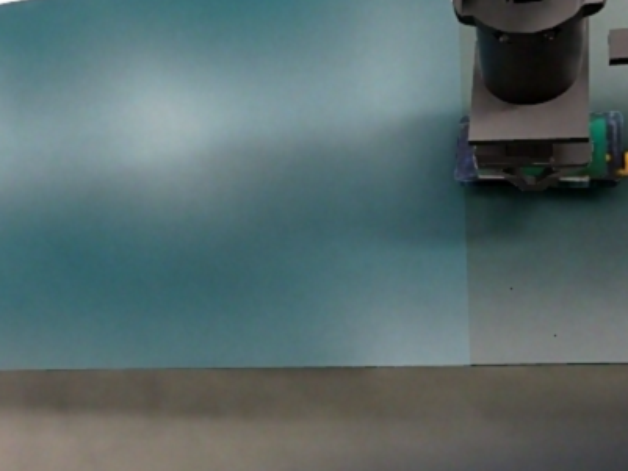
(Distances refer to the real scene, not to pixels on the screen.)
The distance of pixel 613,143 from pixel 85,111 is about 18.4 in.
The distance of pixel 55,218 from pixel 381,343 is about 12.7 in.
The distance of pixel 166,260 from pixel 542,151 is about 12.0 in.
Pixel 166,260 has a depth from the camera of 21.5 in.
Looking at pixel 85,111 and pixel 542,151, the camera sits closer to pixel 542,151.
Of pixel 613,143 and pixel 274,85, nearest the camera position is pixel 613,143.
In this image, the depth of pixel 55,218 is roughly 23.6 in.
